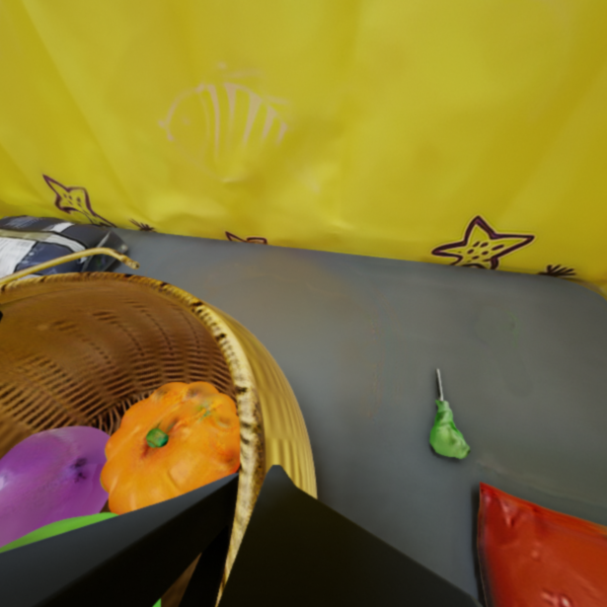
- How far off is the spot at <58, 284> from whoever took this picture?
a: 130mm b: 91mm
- a
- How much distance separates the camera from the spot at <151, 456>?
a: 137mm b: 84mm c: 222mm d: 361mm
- a
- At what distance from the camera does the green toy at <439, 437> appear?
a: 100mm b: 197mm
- b
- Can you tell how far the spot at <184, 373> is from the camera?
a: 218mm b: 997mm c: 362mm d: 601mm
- a
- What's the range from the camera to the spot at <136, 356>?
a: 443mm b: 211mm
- b
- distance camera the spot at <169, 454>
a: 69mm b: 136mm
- b
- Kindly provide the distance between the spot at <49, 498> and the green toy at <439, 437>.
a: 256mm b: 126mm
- a
